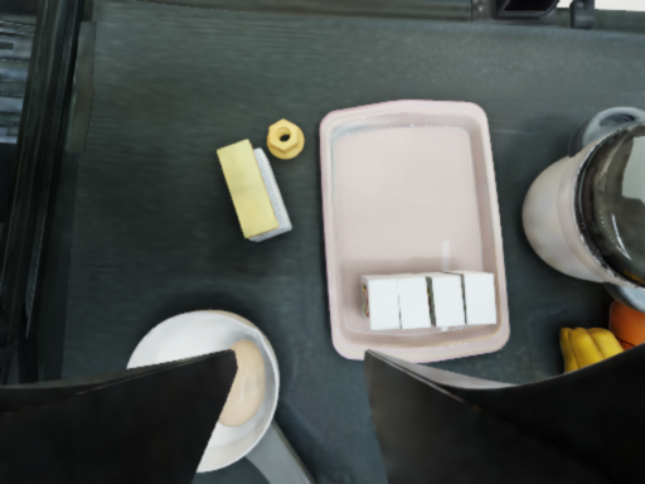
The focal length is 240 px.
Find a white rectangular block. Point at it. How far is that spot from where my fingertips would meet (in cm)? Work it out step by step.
Where the fingertips would meet: at (300, 358), depth ≈ 10.4 cm
White rectangular block: at (381, 308), depth ≈ 17.5 cm
Forward = object depth - fingertip depth = 17.5 - 10.4 = 7.1 cm
Right of the fingertips ≈ 5.3 cm
Down from the fingertips ≈ -0.2 cm
Straight-line distance = √(forward² + right² + down²) = √(7.1² + 5.3² + (-0.2)²) = 8.9 cm
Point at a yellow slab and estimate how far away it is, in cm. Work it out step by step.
Location: (245, 164)
Edge pixels: (233, 145), (262, 234)
Apparent size = √((262 - 233)² + (234 - 145)²) = 94 px
True size ≈ 7.5 cm
Depth = focal length × true size / apparent size = 240 × 7.5 / 94 = 19.1 cm
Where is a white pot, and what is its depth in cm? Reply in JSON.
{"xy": [562, 228], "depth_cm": 17.0}
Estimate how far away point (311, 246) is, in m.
0.217
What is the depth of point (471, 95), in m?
0.223
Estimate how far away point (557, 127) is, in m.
0.220
